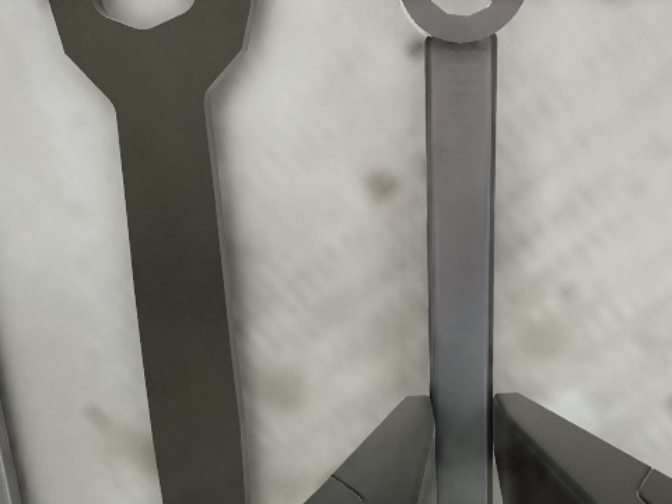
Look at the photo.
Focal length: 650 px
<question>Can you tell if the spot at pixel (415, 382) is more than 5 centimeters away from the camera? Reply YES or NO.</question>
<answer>YES</answer>
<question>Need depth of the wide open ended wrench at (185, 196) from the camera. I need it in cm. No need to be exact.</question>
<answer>12 centimeters</answer>
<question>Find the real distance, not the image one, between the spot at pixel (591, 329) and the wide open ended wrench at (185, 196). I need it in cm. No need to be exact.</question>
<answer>8 centimeters</answer>
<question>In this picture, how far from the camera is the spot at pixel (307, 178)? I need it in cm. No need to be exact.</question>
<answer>12 centimeters</answer>
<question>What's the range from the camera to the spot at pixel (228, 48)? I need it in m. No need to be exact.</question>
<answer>0.11 meters</answer>
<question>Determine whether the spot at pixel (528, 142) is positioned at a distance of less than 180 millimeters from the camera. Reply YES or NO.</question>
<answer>YES</answer>
